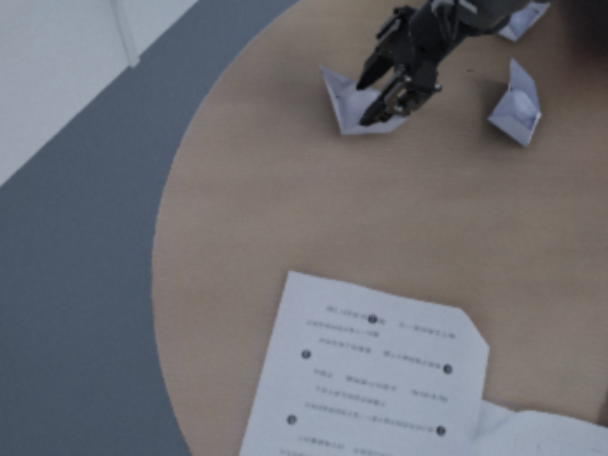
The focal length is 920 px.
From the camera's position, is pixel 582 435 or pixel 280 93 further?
pixel 280 93

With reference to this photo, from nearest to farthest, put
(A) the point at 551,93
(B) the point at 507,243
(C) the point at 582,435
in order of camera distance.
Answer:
(C) the point at 582,435, (B) the point at 507,243, (A) the point at 551,93

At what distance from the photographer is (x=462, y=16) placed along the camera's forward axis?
780mm

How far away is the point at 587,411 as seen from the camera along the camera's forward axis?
86.5cm

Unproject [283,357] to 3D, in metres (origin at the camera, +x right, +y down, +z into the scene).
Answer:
(-0.019, 0.124, 0.886)

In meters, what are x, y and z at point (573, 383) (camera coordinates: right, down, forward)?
(0.253, 0.146, 0.876)

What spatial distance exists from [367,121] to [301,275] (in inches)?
6.75

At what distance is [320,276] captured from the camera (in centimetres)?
92.1

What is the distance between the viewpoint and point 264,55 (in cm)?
103.2

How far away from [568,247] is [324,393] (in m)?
0.288

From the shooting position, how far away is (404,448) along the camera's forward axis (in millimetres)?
850

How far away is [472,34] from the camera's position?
2.628ft

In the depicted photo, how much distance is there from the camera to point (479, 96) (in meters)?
1.008

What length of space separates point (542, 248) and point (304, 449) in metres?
0.311

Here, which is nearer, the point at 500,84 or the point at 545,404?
the point at 545,404

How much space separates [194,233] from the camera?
3.089 feet

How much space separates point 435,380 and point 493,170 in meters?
0.236
